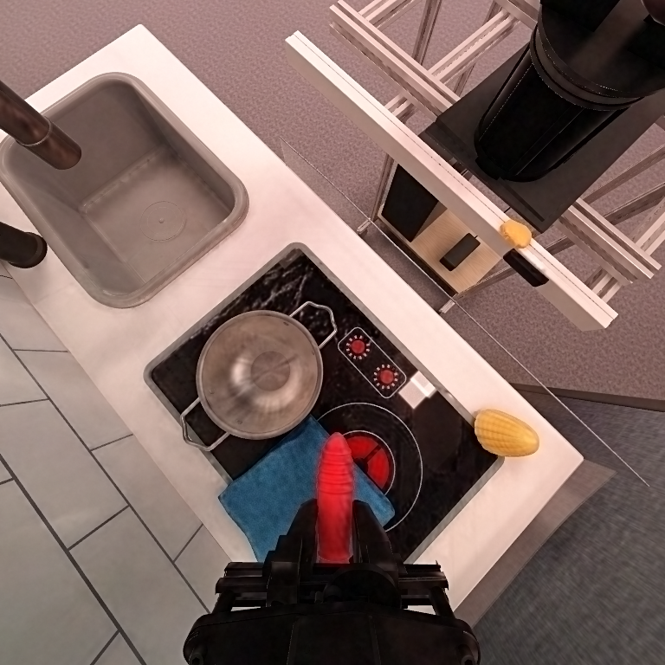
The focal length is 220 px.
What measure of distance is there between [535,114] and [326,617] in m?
0.332

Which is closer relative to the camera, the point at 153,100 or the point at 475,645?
the point at 475,645

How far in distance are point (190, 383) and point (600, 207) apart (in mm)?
1594

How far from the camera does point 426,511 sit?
18.1 centimetres

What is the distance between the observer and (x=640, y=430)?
24.3 centimetres

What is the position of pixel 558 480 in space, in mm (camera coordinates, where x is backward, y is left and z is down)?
(-188, -198, 130)

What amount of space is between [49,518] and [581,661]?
378 millimetres

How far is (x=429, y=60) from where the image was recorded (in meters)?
1.034

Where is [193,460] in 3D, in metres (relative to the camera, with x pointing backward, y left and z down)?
(-0.189, 0.122, 0.112)

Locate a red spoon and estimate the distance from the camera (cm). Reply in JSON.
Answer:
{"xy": [330, 520], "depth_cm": 12.7}

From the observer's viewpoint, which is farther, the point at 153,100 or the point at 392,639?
the point at 153,100

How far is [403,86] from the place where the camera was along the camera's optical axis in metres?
0.258

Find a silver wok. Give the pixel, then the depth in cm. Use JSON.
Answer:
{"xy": [265, 360], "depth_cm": 19.6}

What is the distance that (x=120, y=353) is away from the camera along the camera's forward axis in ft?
0.661

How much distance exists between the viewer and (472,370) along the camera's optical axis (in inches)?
7.91

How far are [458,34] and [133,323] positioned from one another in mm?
1867

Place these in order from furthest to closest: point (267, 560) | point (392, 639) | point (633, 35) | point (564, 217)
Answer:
point (564, 217) → point (633, 35) → point (267, 560) → point (392, 639)

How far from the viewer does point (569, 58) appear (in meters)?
0.140

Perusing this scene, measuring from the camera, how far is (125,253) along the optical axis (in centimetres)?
28.3

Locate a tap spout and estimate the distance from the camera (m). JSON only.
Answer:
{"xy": [24, 125], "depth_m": 0.123}
